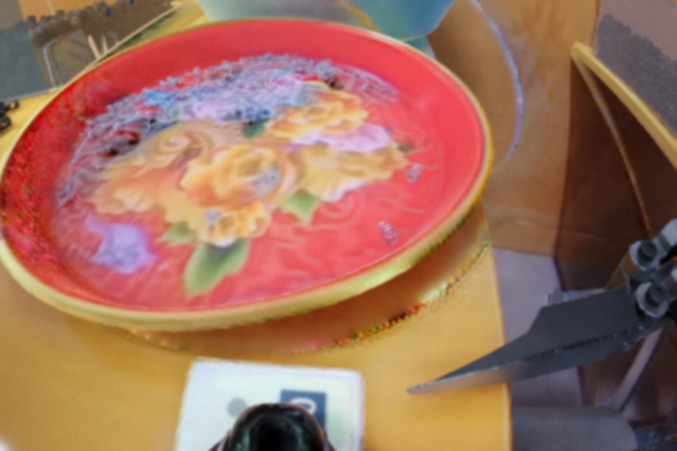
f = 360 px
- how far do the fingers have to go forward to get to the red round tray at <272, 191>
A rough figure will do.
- roughly 8 centimeters
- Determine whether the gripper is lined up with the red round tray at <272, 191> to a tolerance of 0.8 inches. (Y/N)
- N
